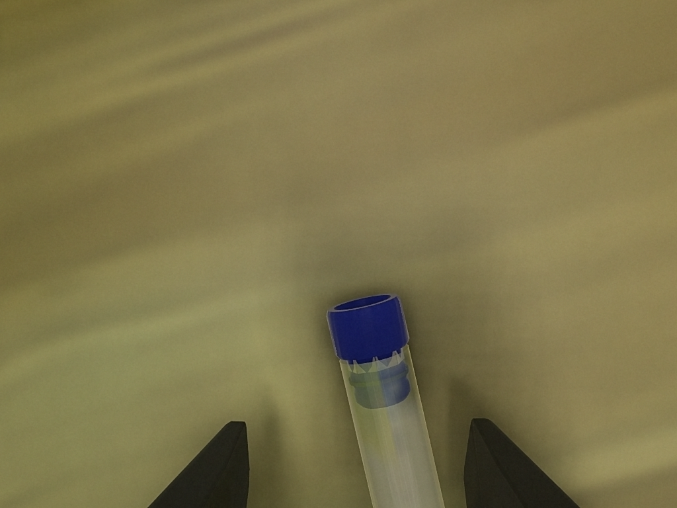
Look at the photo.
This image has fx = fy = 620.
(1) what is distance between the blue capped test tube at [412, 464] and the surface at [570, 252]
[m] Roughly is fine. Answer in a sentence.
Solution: The vector from the blue capped test tube at [412, 464] to the surface at [570, 252] has a length of 0.06 meters.
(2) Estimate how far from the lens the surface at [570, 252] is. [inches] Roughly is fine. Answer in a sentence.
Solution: From where the picture was taken, the surface at [570, 252] is about 5 inches away.
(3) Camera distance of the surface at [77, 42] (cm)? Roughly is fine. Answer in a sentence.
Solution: From where the picture was taken, the surface at [77, 42] is about 14 centimeters away.
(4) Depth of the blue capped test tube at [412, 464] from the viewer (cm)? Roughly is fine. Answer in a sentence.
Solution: The camera is separated from the blue capped test tube at [412, 464] by 13 centimeters.
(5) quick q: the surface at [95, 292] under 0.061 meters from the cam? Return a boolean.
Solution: False
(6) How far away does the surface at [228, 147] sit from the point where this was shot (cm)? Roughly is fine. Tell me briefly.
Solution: The depth of the surface at [228, 147] is 14 centimeters.
